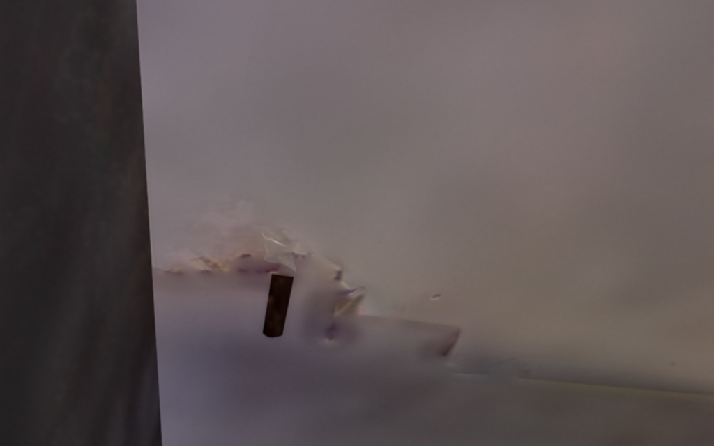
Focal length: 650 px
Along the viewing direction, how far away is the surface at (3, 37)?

342 mm

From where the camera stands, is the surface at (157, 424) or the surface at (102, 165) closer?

the surface at (102, 165)

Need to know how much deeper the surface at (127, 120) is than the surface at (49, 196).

180 mm

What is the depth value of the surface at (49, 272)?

464 mm

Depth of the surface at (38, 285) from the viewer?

446 mm

